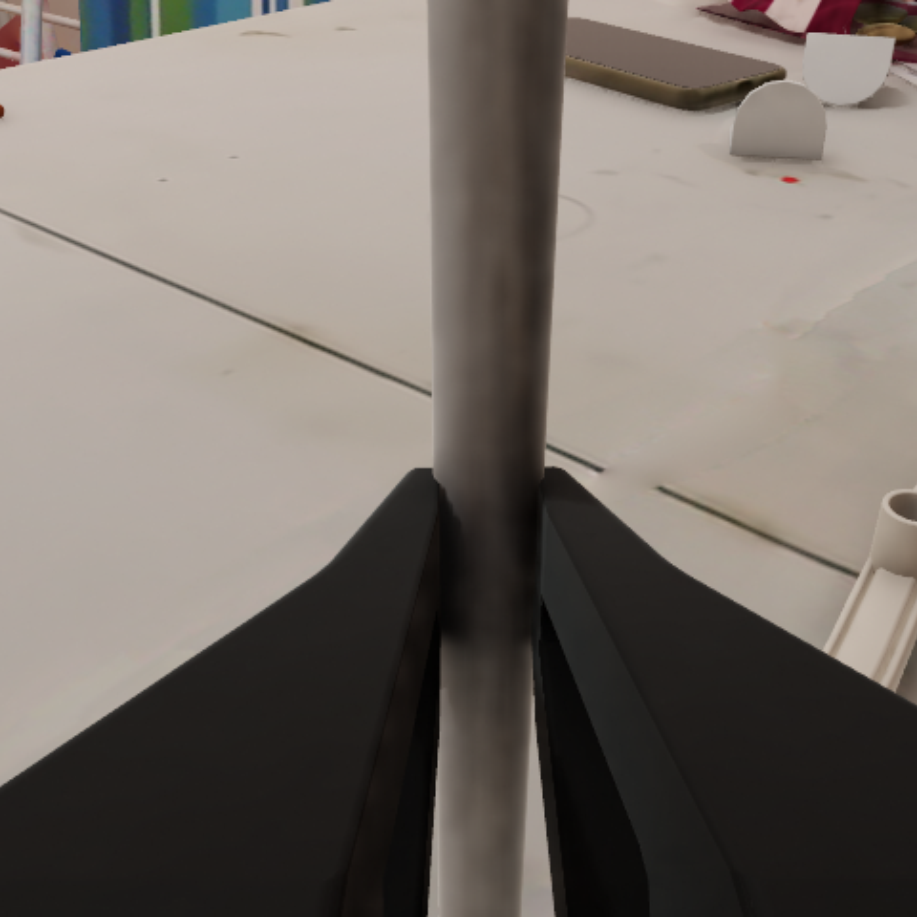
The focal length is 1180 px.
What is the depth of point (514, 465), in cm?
10.8
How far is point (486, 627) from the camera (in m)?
0.119
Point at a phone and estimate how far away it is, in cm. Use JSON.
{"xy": [707, 75], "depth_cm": 61.8}
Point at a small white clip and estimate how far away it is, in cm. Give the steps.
Pixel: (789, 134)
Edges: (735, 117), (825, 121)
Apparent size = sqrt((825 - 735)**2 + (121 - 117)**2) = 90 px
True size ~ 3.9 cm
Distance = focal length * true size / apparent size = 1180 * 3.9 / 90 = 51.1 cm
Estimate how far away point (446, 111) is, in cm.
9.1
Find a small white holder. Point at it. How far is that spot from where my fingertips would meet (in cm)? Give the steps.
Where the fingertips would meet: at (485, 518), depth ~ 12.4 cm
Small white holder: at (854, 81), depth ~ 60.4 cm
Forward = object depth - fingertip depth = 60.4 - 12.4 = 48.0 cm
Right of the fingertips ~ 20.2 cm
Down from the fingertips ~ -19.9 cm
Total distance = sqrt(forward**2 + right**2 + down**2) = sqrt(48.0**2 + 20.2**2 + (-19.9)**2) = 55.7 cm
